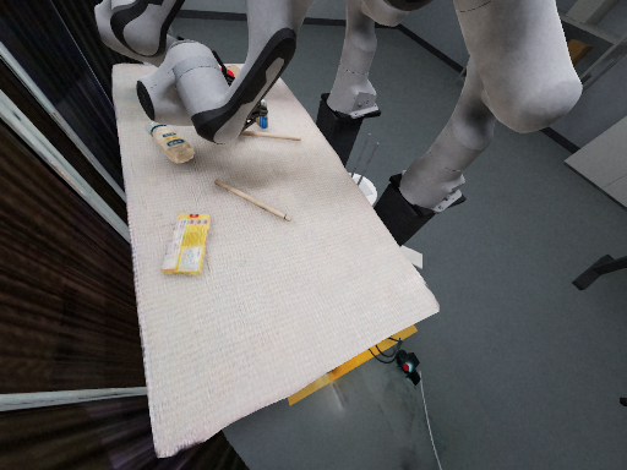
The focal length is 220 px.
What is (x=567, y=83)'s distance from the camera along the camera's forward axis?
353mm

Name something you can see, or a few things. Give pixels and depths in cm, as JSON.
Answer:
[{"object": "mayonnaise bottle", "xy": [163, 135], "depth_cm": 61.4}, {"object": "wooden drumstick", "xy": [241, 193], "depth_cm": 59.2}, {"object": "yellow food packet", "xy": [196, 231], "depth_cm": 50.5}]

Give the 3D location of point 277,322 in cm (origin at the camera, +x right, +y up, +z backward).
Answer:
(-7.4, -17.9, -45.6)

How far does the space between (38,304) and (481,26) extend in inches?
35.52

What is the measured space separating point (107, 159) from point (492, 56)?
1.390m

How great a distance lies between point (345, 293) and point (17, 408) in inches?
20.96

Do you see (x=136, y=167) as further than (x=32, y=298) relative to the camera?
Yes

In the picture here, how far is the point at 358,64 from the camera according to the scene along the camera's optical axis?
76.0 cm

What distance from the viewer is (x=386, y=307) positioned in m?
0.513

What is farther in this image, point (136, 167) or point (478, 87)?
point (136, 167)

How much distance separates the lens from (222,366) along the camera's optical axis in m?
0.401

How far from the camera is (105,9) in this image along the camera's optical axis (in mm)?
524

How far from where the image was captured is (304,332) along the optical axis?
0.455 m

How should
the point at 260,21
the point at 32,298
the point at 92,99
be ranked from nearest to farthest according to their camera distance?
the point at 260,21 → the point at 32,298 → the point at 92,99

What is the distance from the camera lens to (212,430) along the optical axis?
35.3 cm

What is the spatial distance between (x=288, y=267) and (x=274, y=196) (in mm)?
218

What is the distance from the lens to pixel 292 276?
1.684 feet

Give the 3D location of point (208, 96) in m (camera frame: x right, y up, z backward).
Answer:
(-0.191, 0.253, -0.407)
